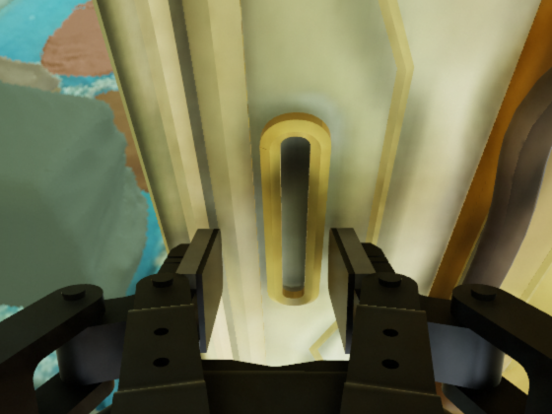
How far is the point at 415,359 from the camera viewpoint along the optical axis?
0.075 m

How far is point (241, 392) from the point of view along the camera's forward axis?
0.251 feet

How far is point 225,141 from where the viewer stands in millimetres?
128

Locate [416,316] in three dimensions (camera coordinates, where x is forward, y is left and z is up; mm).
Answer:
(87, -24, -19)

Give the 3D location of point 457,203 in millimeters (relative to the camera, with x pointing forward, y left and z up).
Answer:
(150, -54, 1)

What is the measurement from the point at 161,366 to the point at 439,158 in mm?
95

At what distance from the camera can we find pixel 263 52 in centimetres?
11.5

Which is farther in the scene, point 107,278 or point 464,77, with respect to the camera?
point 107,278

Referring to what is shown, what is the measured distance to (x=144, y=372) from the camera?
0.072 meters

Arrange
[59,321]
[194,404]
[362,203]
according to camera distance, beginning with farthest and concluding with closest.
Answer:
[362,203], [59,321], [194,404]

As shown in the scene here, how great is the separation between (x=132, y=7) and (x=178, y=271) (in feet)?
0.200

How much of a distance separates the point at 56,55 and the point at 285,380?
7.9 centimetres

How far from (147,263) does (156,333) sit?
0.241 ft

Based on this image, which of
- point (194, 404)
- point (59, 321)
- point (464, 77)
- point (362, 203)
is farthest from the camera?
point (362, 203)

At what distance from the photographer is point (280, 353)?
223mm

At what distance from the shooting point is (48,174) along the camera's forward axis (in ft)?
0.422

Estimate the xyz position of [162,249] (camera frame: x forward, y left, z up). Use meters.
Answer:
(0.147, 0.034, -0.013)

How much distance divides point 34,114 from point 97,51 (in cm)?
2.7

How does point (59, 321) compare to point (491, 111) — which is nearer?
point (59, 321)

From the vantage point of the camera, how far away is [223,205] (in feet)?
0.485

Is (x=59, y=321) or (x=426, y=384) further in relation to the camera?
(x=59, y=321)

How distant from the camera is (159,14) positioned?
0.107m

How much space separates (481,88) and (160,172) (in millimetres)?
87
